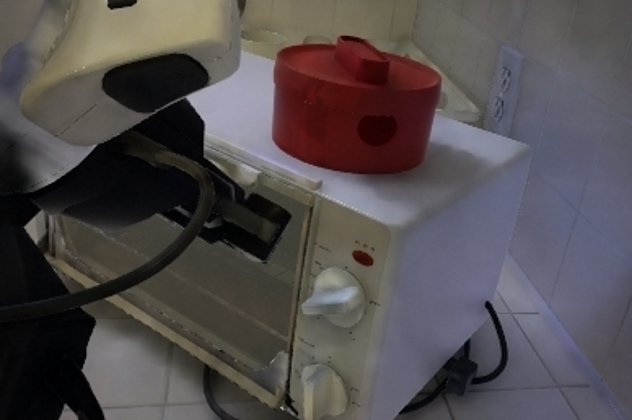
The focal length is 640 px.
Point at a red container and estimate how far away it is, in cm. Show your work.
Pixel: (383, 106)
Opposite edges: (273, 86), (433, 125)
Span in the image = sqrt((433 - 273)**2 + (125 - 86)**2) = 165 px
Real span ~ 11.3 cm
Depth = focal length * real span / span in the image = 640 * 11.3 / 165 = 43.8 cm
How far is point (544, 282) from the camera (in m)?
0.690
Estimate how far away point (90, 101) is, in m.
0.211
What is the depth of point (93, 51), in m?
0.203
